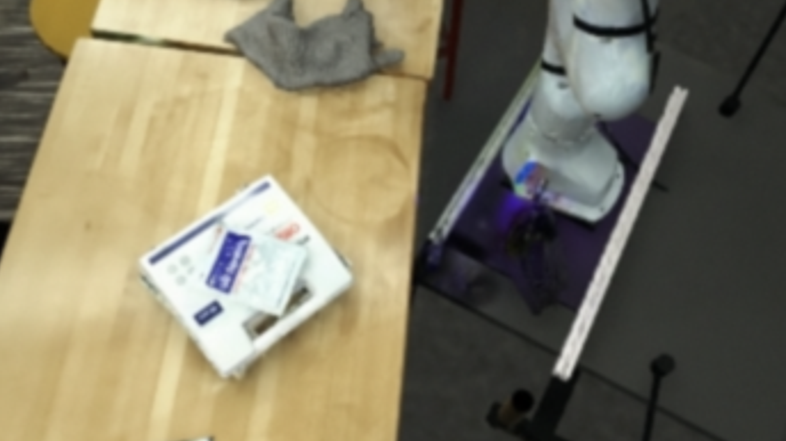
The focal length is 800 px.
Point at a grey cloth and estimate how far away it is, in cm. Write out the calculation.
Position in the image: (305, 51)
Edges: (269, 77), (365, 9)
Apparent span = √((365 - 269)² + (77 - 9)²) = 118 px
Real span ≈ 21.2 cm
Depth = focal length · real span / apparent span = 800 · 21.2 / 118 = 143.7 cm
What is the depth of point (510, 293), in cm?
137.9
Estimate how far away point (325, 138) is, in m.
1.31
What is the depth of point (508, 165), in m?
1.43
